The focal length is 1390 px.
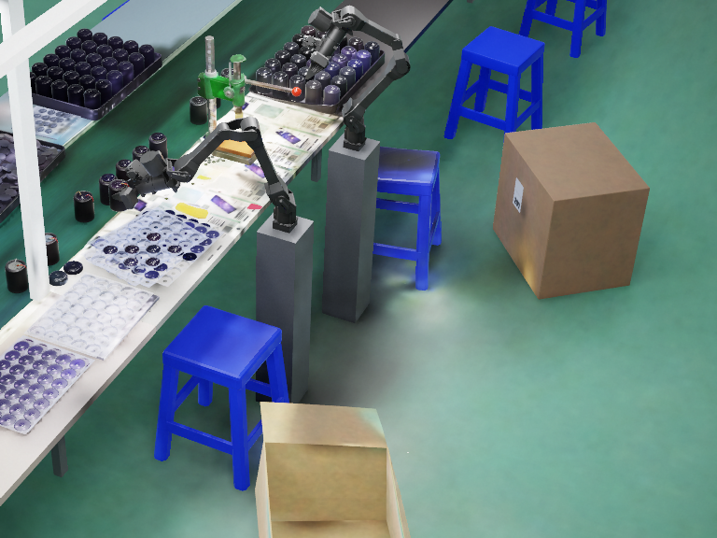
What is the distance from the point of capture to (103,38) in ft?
17.406

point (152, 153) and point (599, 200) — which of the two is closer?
point (152, 153)

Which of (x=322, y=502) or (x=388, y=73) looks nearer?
(x=322, y=502)

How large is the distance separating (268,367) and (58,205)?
2.870 ft

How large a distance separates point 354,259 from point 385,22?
114.1 centimetres

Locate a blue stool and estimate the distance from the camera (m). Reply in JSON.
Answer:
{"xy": [241, 346], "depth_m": 4.463}

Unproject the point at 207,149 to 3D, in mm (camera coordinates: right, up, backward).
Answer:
(-464, 366, -4278)

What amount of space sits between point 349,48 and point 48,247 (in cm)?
159.7

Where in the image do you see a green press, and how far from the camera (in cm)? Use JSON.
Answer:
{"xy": [221, 87], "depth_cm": 471.0}

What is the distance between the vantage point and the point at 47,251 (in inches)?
168.78

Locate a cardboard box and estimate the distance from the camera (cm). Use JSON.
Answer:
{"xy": [585, 213], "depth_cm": 528.2}

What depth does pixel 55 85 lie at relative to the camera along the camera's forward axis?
16.388 feet

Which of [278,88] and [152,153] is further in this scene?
[278,88]

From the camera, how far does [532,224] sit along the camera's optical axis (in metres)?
5.429

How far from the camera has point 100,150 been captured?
4867 mm

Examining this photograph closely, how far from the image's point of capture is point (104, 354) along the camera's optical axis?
12.948 ft

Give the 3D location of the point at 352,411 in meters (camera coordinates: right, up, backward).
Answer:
(-0.019, -0.450, -4.394)

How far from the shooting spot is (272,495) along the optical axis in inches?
172.96

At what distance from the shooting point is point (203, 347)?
4447 mm

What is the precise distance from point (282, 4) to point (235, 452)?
2.177 m

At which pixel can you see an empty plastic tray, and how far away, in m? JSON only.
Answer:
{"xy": [109, 290], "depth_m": 4.179}
